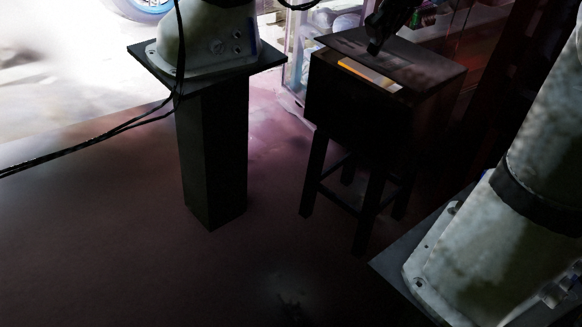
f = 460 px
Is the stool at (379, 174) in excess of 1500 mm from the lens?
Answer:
no
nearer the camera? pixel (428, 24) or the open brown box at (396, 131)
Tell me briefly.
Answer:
The open brown box at (396, 131) is closer.
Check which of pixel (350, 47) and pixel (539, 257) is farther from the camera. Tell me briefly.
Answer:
Pixel (350, 47), I'd say.
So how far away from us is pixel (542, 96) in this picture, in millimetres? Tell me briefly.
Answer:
447 mm from the camera.
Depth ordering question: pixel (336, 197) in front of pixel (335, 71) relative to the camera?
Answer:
no
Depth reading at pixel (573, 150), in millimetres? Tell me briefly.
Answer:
420 mm.
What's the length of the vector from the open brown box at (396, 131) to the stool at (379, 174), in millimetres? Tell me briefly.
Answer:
~127 mm
